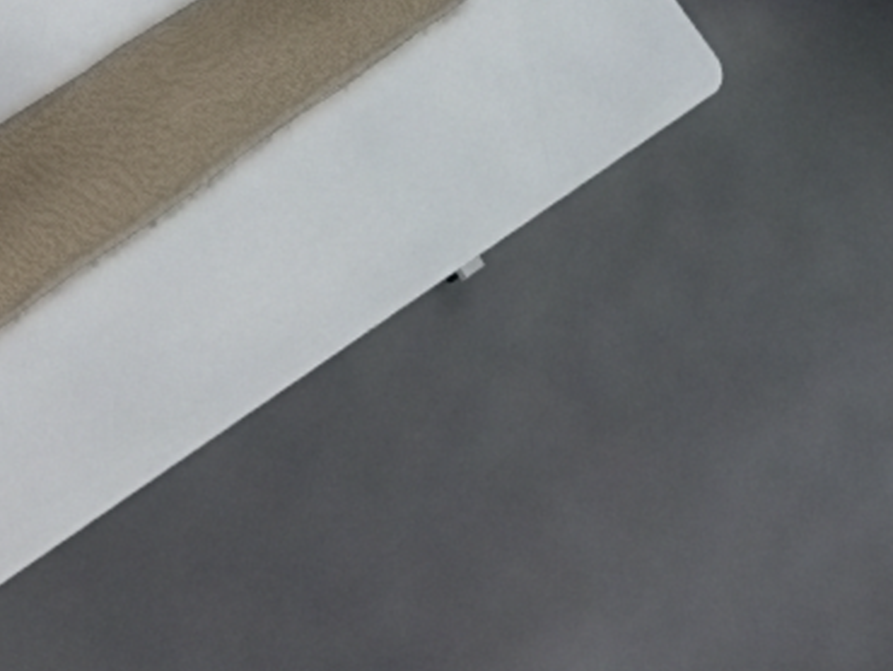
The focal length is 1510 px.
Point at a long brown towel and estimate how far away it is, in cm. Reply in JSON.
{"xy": [336, 22], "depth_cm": 172.4}
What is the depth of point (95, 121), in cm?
156.6
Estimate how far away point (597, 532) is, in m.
2.519
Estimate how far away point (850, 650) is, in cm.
264.8
